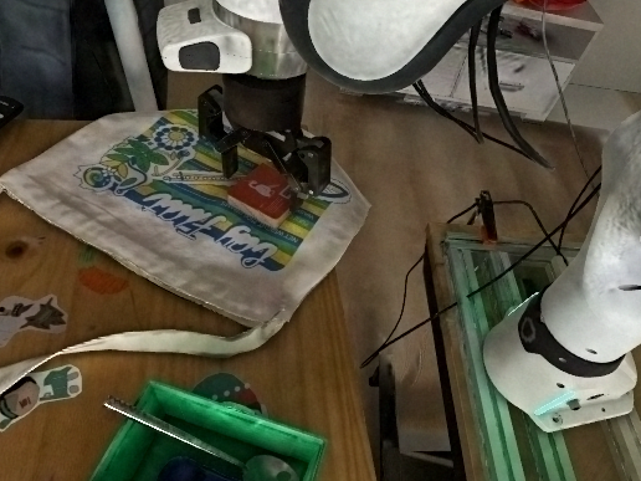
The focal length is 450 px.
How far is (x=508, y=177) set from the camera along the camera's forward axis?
2.08 metres

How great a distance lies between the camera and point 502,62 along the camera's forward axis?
6.877 feet

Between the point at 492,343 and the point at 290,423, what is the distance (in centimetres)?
35.9

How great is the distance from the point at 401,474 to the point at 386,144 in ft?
4.68

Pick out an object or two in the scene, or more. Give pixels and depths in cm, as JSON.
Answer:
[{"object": "white tote bag", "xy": [142, 219], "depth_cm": 50.3}, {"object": "small red board book", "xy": [255, 189], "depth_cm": 52.4}, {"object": "silver spoon", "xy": [265, 471], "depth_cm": 36.3}]

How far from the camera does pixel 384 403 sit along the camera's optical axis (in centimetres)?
123.8

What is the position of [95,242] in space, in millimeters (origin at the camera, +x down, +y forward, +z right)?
(2, 473, -224)

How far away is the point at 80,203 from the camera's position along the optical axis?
1.657 feet

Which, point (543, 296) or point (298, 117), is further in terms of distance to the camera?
point (543, 296)

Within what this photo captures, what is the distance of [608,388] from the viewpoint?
0.55 metres

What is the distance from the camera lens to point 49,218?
0.49 metres

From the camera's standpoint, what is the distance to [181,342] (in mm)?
413

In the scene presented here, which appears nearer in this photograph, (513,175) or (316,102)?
(513,175)

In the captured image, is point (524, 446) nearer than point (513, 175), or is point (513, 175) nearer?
point (524, 446)

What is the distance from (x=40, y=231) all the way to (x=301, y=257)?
26.6 centimetres

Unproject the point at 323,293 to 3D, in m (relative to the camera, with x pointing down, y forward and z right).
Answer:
(0.056, 0.475, 0.005)

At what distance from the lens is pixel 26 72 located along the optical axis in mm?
665

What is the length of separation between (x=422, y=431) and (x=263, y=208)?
1.09 m
